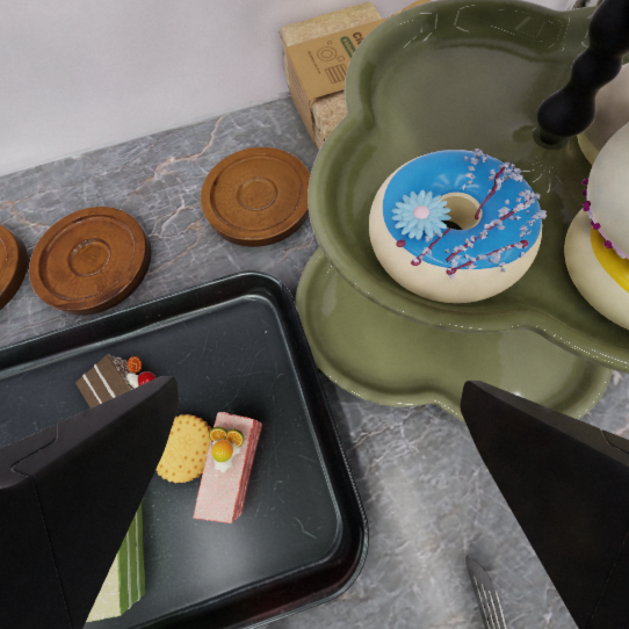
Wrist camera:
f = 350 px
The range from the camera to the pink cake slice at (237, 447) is 23.6 cm.
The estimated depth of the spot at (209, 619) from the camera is 22.5 cm.
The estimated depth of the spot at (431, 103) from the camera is 20.6 cm.
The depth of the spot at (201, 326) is 30.4 cm.
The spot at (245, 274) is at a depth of 29.7 cm.
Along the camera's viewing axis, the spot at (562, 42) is 21.2 cm out.
